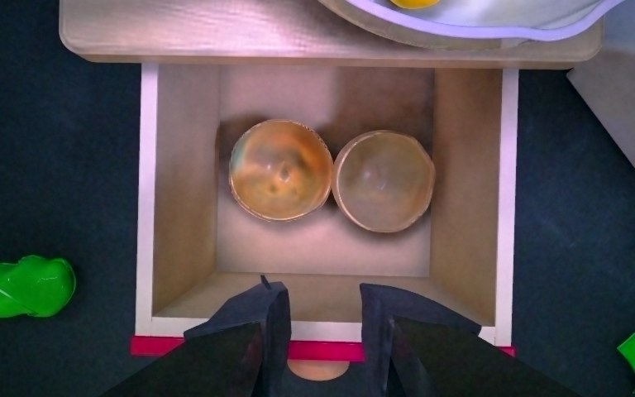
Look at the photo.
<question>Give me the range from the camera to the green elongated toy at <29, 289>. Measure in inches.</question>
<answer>8.2 inches</answer>
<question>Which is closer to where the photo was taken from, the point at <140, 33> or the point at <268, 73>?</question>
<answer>the point at <140, 33></answer>
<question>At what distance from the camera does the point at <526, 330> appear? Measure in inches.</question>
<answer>9.3 inches</answer>
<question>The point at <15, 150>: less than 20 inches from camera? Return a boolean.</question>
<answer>true</answer>
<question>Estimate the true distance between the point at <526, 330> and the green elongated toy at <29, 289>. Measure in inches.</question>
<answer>9.4 inches</answer>
